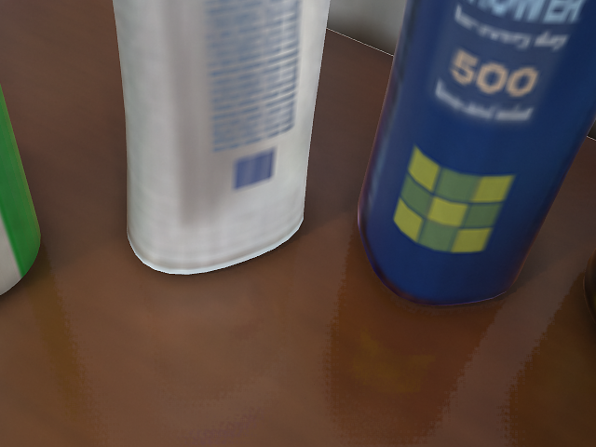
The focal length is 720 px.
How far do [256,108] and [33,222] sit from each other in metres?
0.109

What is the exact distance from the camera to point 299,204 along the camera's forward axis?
30.2cm

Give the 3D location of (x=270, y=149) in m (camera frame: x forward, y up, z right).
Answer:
(0.259, 0.027, -0.010)

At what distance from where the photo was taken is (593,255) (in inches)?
11.87

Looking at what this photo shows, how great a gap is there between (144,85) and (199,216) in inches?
2.35

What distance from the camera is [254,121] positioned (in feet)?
0.807

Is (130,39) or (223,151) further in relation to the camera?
(223,151)

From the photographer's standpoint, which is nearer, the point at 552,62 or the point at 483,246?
the point at 552,62

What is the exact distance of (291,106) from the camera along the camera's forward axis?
0.826 ft

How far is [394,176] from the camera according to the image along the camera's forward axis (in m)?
0.268

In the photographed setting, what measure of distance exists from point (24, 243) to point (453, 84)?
173mm

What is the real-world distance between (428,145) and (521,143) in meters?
0.029

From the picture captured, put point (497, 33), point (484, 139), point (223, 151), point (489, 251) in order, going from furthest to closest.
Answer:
point (489, 251)
point (223, 151)
point (484, 139)
point (497, 33)

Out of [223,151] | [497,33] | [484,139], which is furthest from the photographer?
[223,151]

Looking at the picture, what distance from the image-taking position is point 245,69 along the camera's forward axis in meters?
0.230

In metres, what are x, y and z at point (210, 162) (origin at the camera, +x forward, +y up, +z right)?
(0.251, 0.021, -0.031)

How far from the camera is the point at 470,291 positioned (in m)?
0.288

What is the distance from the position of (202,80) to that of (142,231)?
81 millimetres

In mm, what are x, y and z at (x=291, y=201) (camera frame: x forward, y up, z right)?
(293, 9, -2)

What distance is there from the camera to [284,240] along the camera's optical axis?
1.015ft

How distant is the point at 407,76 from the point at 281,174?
0.201 ft

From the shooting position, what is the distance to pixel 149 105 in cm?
23.4

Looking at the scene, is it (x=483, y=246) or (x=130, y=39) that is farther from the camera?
(x=483, y=246)
